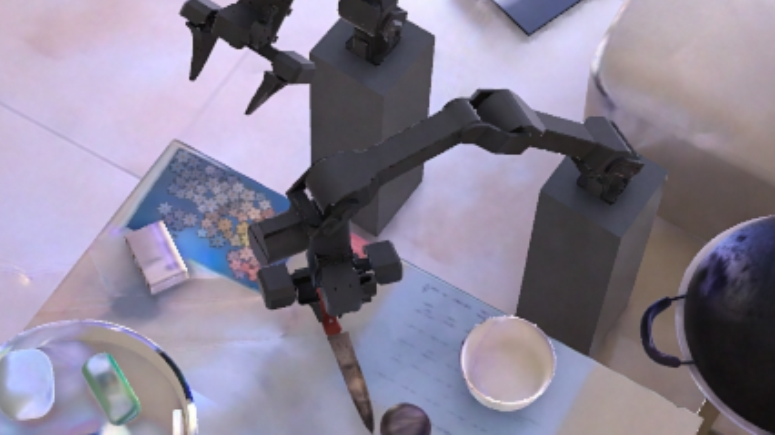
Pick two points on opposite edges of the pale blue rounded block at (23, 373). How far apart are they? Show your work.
Physical size ≈ 8.8 cm
Edge pixels: (22, 349), (27, 418)
Size in pixels = √((27 − 22)² + (418 − 349)²) = 69 px
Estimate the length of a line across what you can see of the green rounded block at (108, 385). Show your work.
Physical size ≈ 9.8 cm
Edge pixels: (92, 357), (130, 422)
Size in pixels = √((130 − 92)² + (422 − 357)²) = 75 px
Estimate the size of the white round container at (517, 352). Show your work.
Physical size ≈ 12.7 cm
Edge pixels: (458, 364), (554, 364)
Size in pixels = 554 − 458 = 96 px
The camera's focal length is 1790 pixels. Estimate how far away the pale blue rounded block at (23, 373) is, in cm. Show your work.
Depth = focal length × physical size / size in pixels = 1790 × 8.8 / 69 = 228.3 cm
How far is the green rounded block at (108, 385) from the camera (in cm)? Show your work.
Depth = focal length × physical size / size in pixels = 1790 × 9.8 / 75 = 233.9 cm
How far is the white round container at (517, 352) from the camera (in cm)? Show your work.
Depth = focal length × physical size / size in pixels = 1790 × 12.7 / 96 = 236.8 cm
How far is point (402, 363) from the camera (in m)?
2.431
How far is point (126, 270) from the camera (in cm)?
248.9
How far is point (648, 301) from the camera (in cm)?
303.2
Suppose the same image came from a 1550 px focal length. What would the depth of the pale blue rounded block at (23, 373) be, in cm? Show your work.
Depth = focal length × physical size / size in pixels = 1550 × 8.8 / 69 = 197.7 cm
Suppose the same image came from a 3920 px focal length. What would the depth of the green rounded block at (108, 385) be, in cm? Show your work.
Depth = focal length × physical size / size in pixels = 3920 × 9.8 / 75 = 512.2 cm
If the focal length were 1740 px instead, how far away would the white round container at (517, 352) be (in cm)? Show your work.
Depth = focal length × physical size / size in pixels = 1740 × 12.7 / 96 = 230.2 cm
